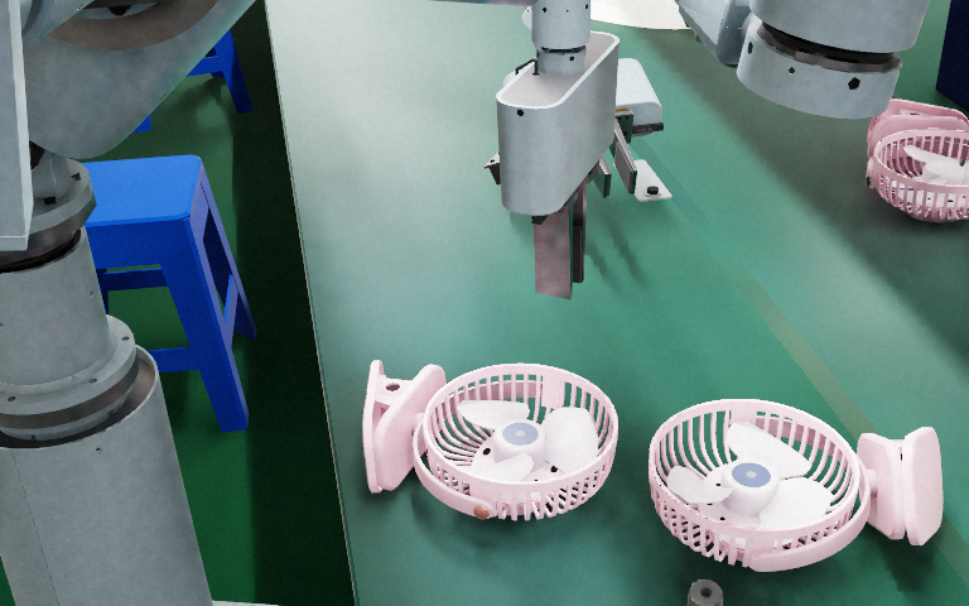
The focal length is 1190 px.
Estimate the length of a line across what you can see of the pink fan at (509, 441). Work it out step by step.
Actual span ≈ 20.9 cm
Edge pixels: (362, 437), (615, 444)
Span in the image = √((615 - 362)² + (444 - 437)²) = 253 px
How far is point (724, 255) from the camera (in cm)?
131.0
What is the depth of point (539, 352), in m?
1.159
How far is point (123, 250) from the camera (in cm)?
214.2
